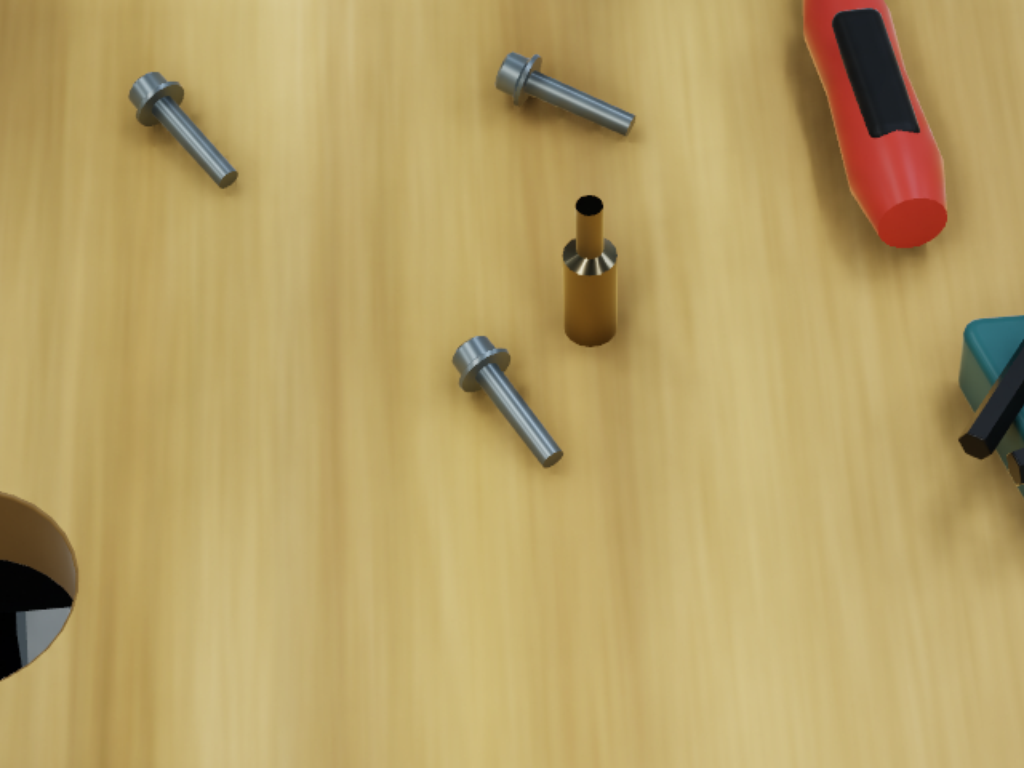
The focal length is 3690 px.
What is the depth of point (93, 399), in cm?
80.6
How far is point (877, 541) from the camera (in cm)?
78.1
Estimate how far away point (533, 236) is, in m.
0.836
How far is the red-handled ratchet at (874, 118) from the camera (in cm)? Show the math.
Physical size ~ 2.0 cm
Edges: (835, 131), (919, 105)
Size in pixels = sqrt((919 - 835)**2 + (131 - 105)**2) = 88 px
Depth = focal length * physical size / size in pixels = 3690 * 2.0 / 88 = 83.9 cm
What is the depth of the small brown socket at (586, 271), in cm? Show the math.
Physical size ~ 1.2 cm
Edges: (563, 271), (617, 271)
Size in pixels = 617 - 563 = 54 px
Depth = focal length * physical size / size in pixels = 3690 * 1.2 / 54 = 82.0 cm
